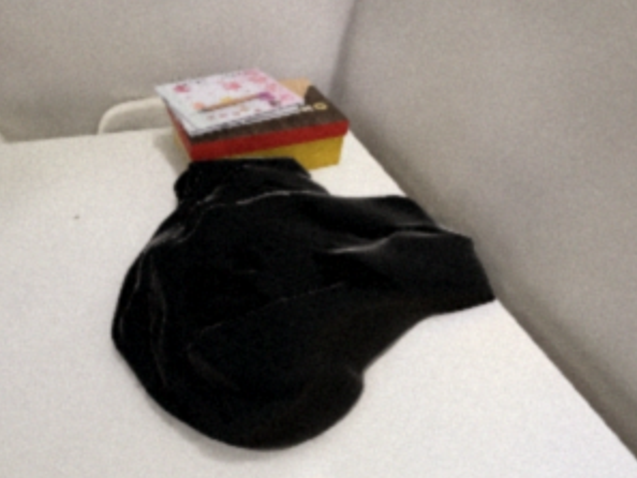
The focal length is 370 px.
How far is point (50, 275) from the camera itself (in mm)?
513

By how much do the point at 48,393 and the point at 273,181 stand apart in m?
0.36

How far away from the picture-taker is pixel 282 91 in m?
0.68

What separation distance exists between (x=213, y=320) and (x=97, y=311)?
0.17 meters

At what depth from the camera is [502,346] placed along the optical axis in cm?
50.9

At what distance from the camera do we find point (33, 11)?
0.61 metres

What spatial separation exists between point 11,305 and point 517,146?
68.6 cm

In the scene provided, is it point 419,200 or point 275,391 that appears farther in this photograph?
point 419,200

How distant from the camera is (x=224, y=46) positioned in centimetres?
75.9

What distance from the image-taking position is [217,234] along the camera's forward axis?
0.43m

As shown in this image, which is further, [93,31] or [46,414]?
[93,31]

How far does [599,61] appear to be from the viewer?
0.38 meters

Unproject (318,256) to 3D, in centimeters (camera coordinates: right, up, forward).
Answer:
(0.5, -1.5, 47.0)

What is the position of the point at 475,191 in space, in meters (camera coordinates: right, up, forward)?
(0.269, 0.087, 0.606)

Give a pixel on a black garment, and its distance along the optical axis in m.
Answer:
(249, 262), 0.445 m

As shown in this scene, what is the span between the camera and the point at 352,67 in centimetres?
86.0

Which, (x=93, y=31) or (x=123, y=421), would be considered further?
(x=93, y=31)

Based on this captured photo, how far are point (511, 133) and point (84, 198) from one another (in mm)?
663
